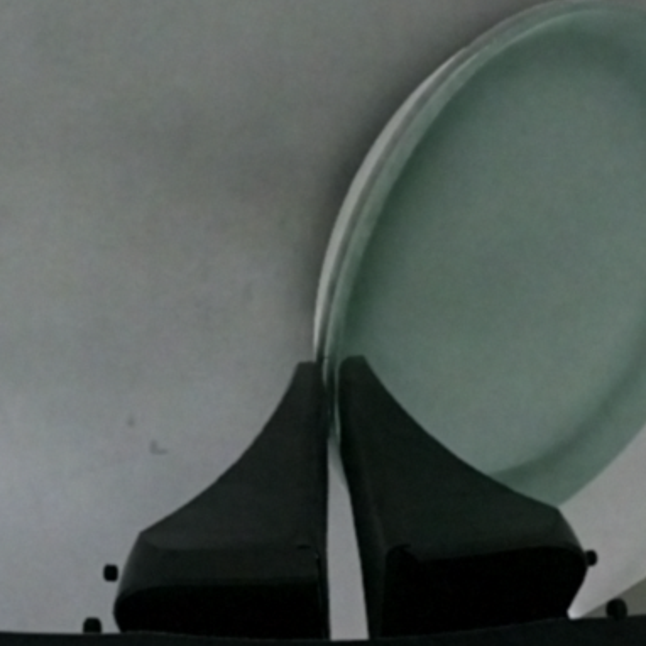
The surface at (104, 335) has a depth from the camera of 12 cm.
Of the surface at (132, 65) and the surface at (557, 78), the one sitting further away is the surface at (557, 78).
Looking through the camera, the surface at (183, 570) is about 5 cm away.
The straight-line distance between the surface at (183, 570) and the surface at (183, 339) is 8 cm.
The range from the camera to the surface at (408, 333) is 14 cm.
The surface at (247, 421) is at a depth of 15 cm.
Relative to the camera, the surface at (183, 339) sits at a depth of 13 cm.
